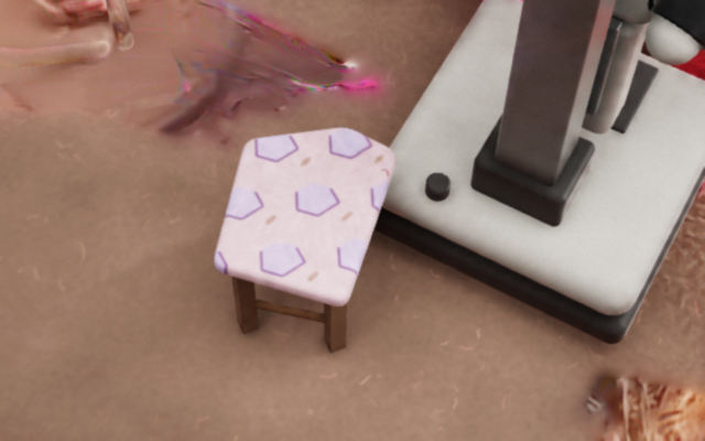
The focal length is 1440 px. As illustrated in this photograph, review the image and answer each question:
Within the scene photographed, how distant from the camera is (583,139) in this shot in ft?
7.520

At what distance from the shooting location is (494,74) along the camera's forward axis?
2.455 metres

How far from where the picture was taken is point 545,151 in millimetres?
2174

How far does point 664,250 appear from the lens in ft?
7.875

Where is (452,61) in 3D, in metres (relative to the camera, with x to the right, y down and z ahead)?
(0.171, -0.273, 2.474)

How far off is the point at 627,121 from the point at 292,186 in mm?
582

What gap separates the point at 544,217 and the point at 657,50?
39.2cm

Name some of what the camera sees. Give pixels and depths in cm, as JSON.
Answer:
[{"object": "low stool", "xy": [334, 200], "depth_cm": 223.9}]

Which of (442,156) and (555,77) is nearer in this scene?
(555,77)

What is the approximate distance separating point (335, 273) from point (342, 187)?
5.99 inches

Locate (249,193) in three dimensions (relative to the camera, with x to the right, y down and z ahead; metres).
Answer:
(-0.160, -0.042, 2.240)

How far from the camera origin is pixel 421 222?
236.5cm

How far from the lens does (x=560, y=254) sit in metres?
2.287

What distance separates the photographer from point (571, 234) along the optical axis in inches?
90.66

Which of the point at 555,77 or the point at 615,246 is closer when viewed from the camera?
the point at 555,77

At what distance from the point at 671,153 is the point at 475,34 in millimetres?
395

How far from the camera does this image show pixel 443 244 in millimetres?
2394

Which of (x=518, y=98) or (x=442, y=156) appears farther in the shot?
(x=442, y=156)
